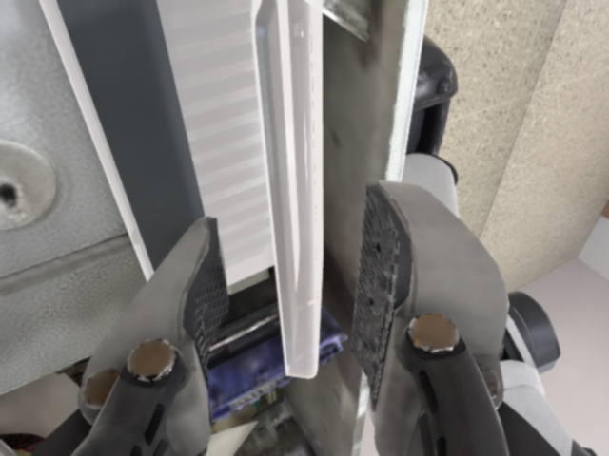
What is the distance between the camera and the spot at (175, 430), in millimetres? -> 91 mm.
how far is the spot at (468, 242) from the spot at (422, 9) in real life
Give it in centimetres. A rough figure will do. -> 12 cm.
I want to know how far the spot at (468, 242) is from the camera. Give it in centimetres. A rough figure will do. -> 9 cm.
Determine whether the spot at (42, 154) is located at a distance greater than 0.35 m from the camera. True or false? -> False.
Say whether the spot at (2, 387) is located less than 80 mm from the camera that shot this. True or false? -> False.
